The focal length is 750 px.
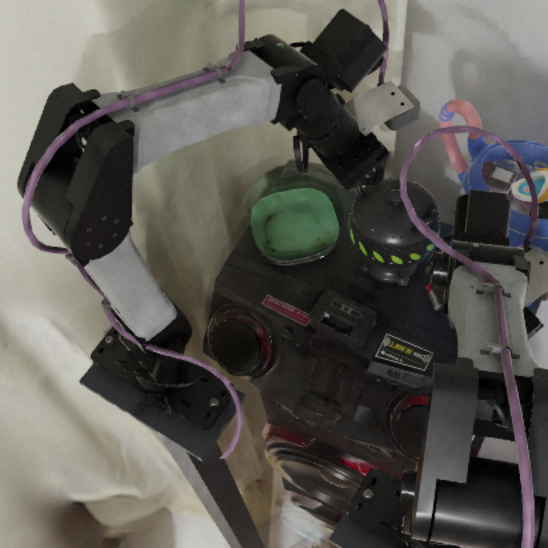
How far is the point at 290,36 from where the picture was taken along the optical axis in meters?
1.091

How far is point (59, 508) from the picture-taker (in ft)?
5.560

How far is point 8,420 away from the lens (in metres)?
1.338

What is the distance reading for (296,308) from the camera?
3.713ft

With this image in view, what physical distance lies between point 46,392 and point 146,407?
0.348 metres

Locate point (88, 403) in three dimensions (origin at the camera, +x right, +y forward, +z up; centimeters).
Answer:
(-34.2, 137.6, -23.9)

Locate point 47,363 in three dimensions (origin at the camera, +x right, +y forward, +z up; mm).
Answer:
(-371, 1221, -147)

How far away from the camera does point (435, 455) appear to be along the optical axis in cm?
49.5

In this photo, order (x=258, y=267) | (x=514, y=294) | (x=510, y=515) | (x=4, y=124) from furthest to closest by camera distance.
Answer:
(x=258, y=267) > (x=4, y=124) > (x=514, y=294) > (x=510, y=515)

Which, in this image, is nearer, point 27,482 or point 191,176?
point 191,176

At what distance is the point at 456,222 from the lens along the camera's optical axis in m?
0.789

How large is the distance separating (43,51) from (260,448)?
1432 mm

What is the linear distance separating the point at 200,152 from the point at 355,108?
0.283 m

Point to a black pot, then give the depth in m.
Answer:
[402,262], 1.052 m

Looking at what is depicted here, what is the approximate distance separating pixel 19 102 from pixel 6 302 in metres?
0.385

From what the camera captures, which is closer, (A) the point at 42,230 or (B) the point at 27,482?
(A) the point at 42,230

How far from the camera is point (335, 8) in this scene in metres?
1.011

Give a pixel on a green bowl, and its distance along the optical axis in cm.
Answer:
(276, 236), 119.2 cm

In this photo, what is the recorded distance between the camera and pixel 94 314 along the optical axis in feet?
3.620
